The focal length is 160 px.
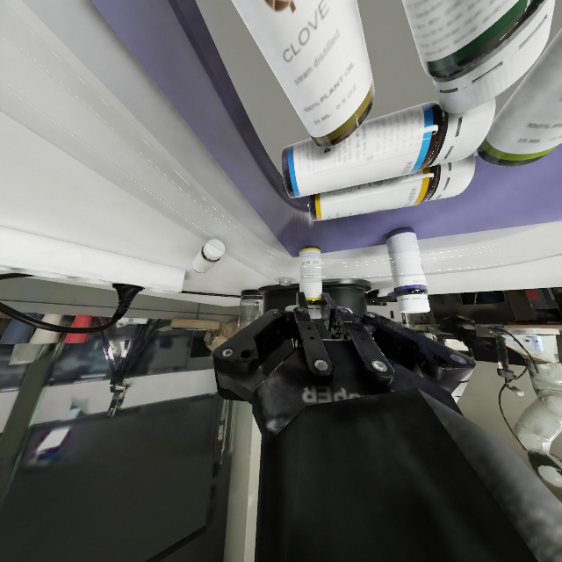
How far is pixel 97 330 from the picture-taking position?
22.0 centimetres

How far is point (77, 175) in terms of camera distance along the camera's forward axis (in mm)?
113

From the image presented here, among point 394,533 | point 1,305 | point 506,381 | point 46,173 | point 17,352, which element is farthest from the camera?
point 506,381

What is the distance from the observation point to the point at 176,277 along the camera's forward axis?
292 mm

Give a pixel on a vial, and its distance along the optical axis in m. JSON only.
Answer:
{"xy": [395, 152], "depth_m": 0.066}

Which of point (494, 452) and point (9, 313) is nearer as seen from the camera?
point (494, 452)

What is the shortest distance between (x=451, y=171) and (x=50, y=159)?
228mm

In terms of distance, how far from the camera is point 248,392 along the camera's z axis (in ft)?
0.248

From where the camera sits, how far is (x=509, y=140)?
0.064 metres

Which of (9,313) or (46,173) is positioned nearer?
(46,173)

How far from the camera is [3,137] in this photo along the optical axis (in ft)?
0.298

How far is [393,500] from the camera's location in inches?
1.07

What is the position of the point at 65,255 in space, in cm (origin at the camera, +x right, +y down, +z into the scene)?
(-27.0, -3.1, 20.6)

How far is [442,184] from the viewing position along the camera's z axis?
0.268 feet

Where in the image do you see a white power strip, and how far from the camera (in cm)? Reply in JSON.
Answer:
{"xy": [34, 248], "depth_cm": 19.1}

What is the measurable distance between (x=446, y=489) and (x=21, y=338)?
149.8 cm

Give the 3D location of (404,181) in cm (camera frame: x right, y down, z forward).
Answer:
(6.2, -5.0, 8.3)

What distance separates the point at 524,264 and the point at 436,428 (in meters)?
0.384

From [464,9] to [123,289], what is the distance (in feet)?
1.158
